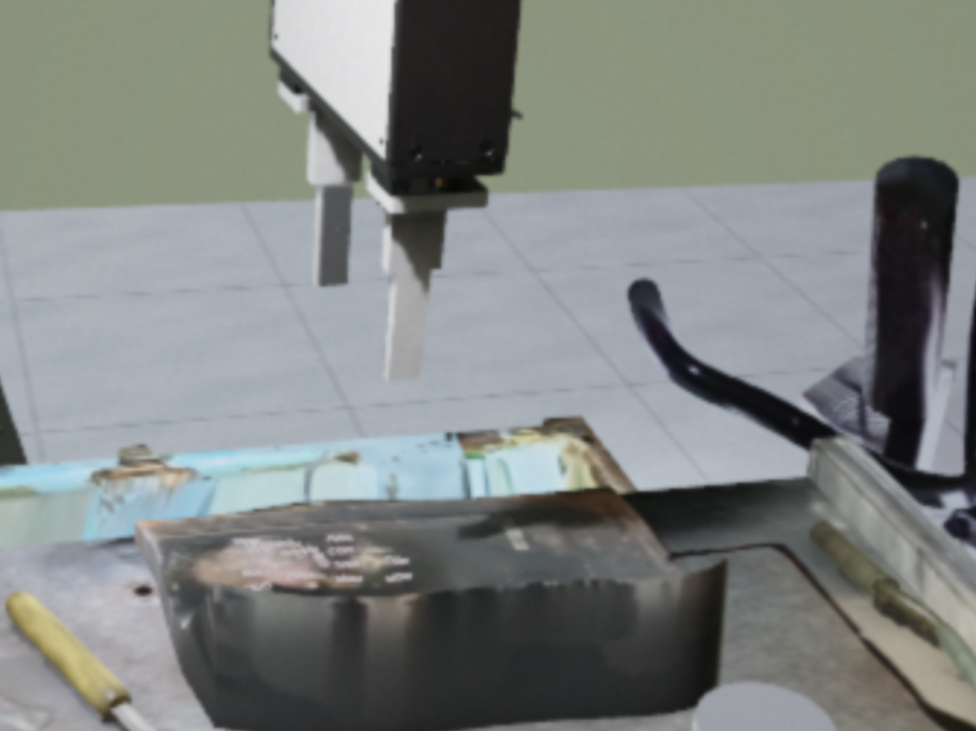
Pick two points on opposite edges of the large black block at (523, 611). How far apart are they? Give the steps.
Actual span ≈ 20.8 cm
Opposite edges: (169, 629), (727, 602)
Span in the image = √((727 - 169)² + (629 - 602)²) = 559 px
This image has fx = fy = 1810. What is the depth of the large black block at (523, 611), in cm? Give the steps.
Distance from the camera = focal length × actual span / span in the image = 1810 × 20.8 / 559 = 67.3 cm
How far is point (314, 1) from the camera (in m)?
0.689
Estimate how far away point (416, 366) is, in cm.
69.0
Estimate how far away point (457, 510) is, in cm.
78.9
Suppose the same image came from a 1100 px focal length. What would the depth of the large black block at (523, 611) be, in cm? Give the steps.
Distance from the camera = focal length × actual span / span in the image = 1100 × 20.8 / 559 = 40.9 cm
